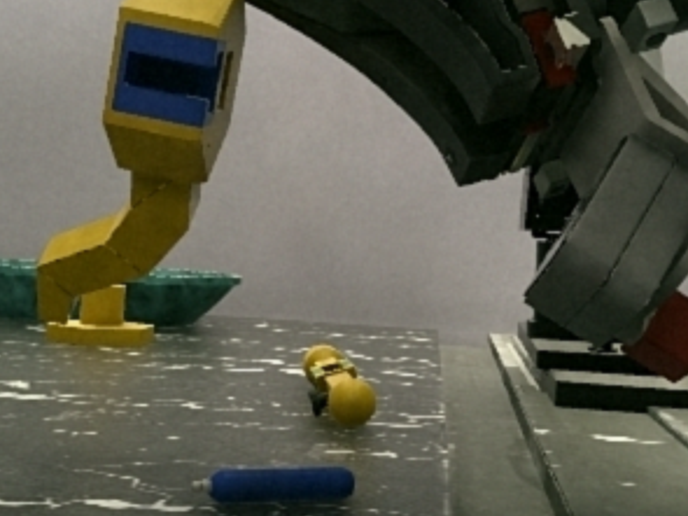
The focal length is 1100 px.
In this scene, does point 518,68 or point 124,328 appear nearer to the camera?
point 518,68

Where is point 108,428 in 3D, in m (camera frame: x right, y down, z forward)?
(-0.085, 0.062, 0.401)

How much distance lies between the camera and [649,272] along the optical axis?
0.26 metres

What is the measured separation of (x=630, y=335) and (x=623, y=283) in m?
0.05

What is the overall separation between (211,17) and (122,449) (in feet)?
0.51

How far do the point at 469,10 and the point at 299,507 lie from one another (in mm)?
141

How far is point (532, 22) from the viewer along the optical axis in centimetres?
28.7

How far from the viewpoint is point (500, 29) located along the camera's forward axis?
0.28 meters

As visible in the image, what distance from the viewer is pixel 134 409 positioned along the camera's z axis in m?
0.45

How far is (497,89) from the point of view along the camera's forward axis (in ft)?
0.90

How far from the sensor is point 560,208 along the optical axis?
0.65m

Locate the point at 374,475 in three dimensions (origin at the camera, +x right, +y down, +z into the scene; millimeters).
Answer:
(10, 68, 349)

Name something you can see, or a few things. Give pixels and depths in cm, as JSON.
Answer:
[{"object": "blue cylinder", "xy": [320, 477], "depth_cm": 30.5}]

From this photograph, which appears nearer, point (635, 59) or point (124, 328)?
point (635, 59)

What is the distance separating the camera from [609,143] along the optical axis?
0.964 feet

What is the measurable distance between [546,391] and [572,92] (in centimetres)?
31.8

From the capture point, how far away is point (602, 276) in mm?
261
